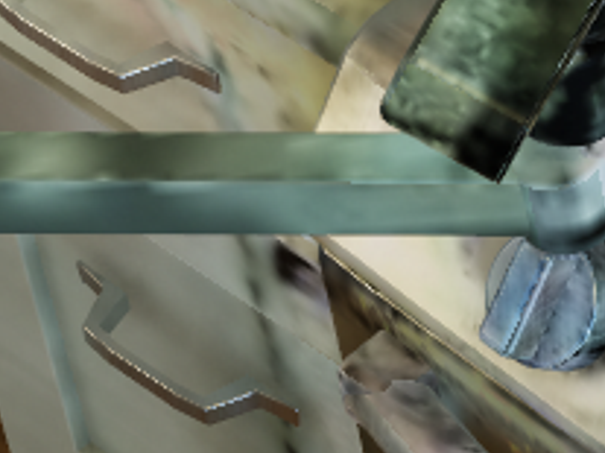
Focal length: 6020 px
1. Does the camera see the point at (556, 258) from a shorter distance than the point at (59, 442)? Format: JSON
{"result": true}
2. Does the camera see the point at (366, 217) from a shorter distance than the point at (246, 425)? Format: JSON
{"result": true}
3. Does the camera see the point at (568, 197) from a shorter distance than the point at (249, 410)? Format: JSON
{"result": true}
